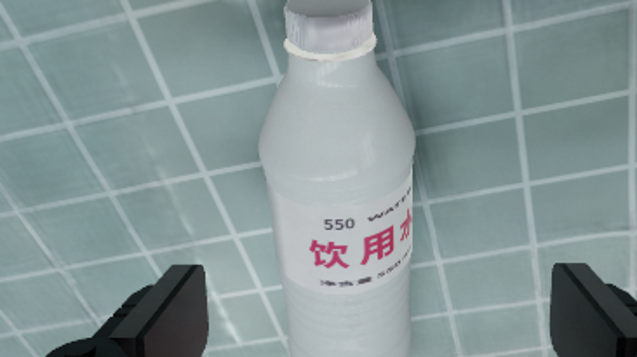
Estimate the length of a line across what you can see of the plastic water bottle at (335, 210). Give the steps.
Physical size ~ 5.5 cm
Opposite edges: (269, 210), (412, 210)
Size in the image = 412 - 269 = 143 px
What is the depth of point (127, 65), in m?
0.24
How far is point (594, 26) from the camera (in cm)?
22.8
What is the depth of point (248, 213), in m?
0.28
